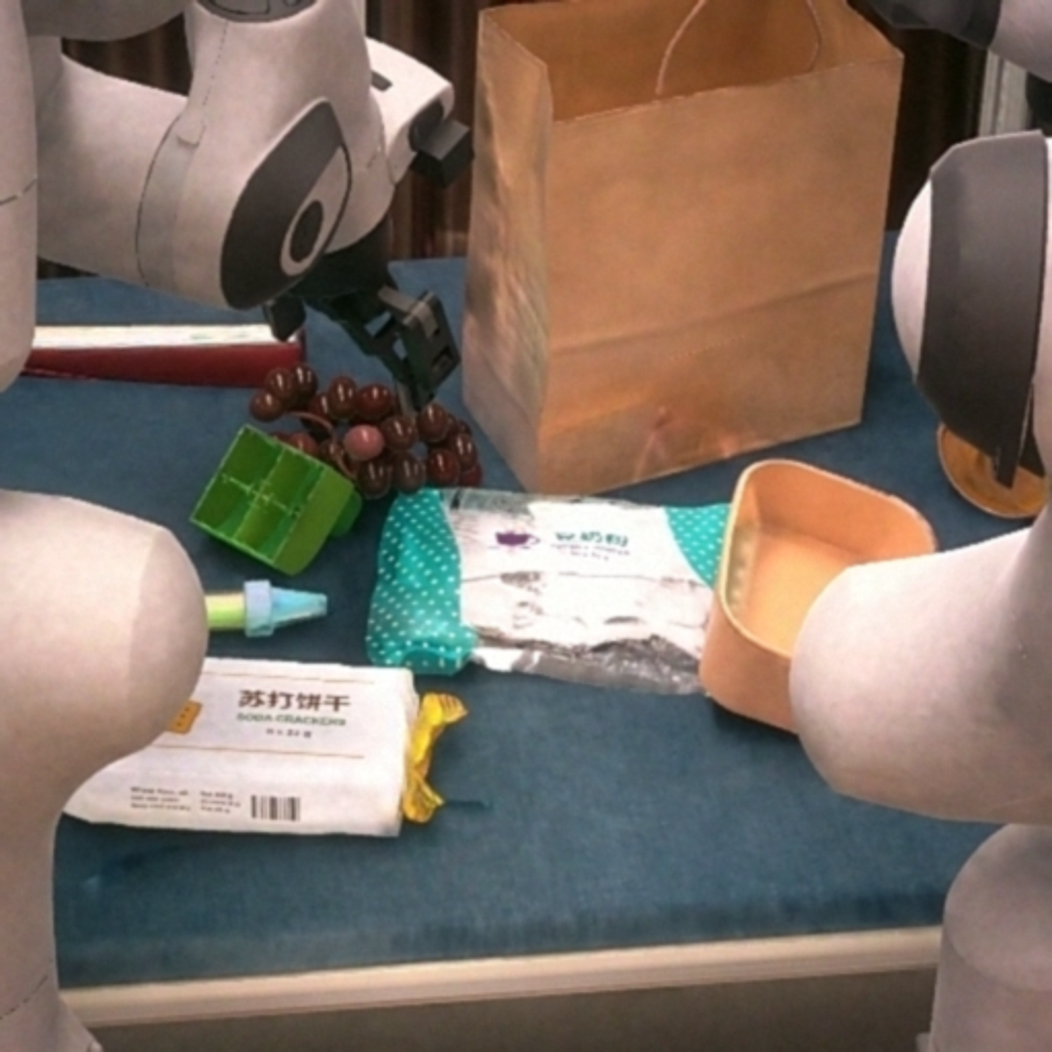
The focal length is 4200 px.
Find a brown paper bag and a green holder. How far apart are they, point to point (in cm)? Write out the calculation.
Brown paper bag: pixel (598, 227), depth ≈ 231.0 cm
Green holder: pixel (270, 500), depth ≈ 233.4 cm
Gap in the image plane ≈ 23.6 cm
Depth gap = 233.4 - 231.0 = 2.4 cm
Distance = √(gap in the image plane² + depth gap²) = √(23.6² + 2.4²) = 23.7 cm
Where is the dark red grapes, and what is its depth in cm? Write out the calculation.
Position in the image: (370, 418)
Edge pixels: (251, 400), (482, 477)
Size in pixels = √((482 - 251)² + (477 - 400)²) = 243 px
Physical size ≈ 14.0 cm
Distance from the camera = focal length × physical size / size in pixels = 4200 × 14.0 / 243 = 242.0 cm
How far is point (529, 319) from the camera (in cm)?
234.6
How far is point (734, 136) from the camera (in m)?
2.314
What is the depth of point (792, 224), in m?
2.357
